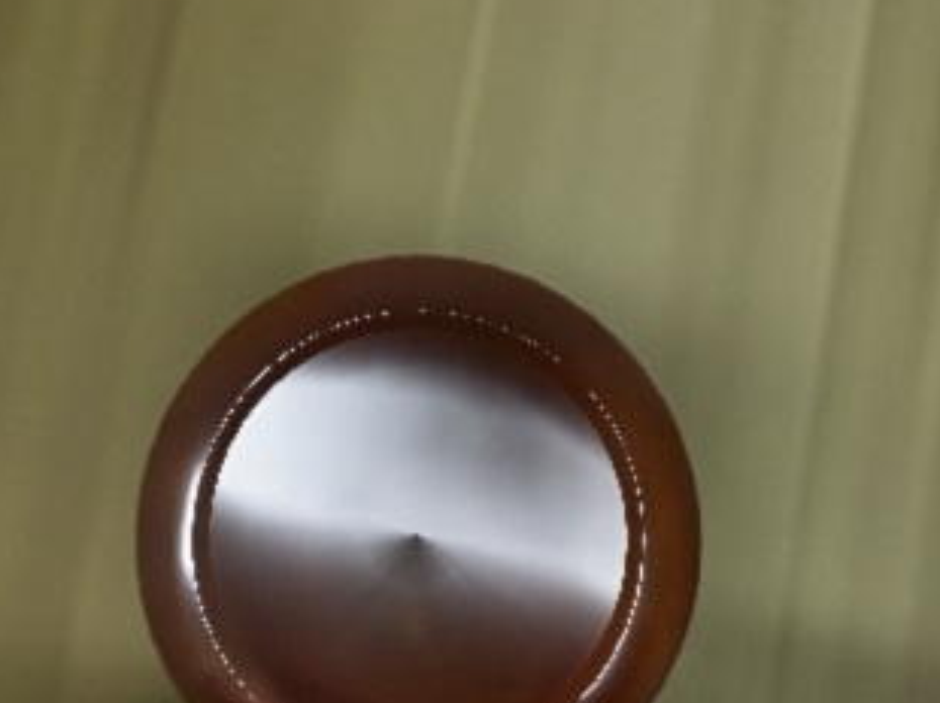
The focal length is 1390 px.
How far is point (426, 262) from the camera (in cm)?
15.4
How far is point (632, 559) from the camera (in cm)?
14.9
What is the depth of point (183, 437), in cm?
15.1
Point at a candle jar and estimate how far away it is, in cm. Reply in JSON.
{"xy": [386, 528], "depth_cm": 15.1}
